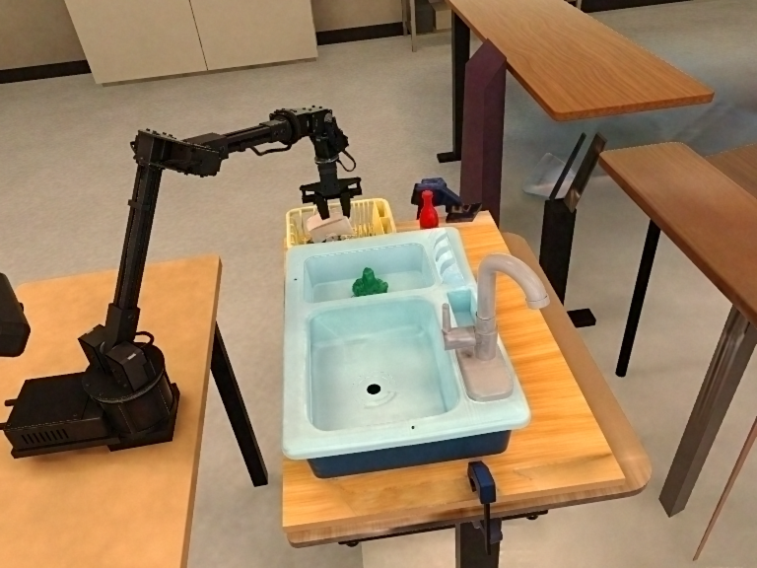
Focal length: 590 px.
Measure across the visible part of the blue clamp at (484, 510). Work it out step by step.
Real size ~ 10.8 cm
Edges: (478, 461), (490, 553)
Size in the image = sqrt((490 - 478)**2 + (553 - 461)**2) = 93 px
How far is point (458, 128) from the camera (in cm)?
272.9
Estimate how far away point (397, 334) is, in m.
0.815
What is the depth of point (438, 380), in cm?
73.9
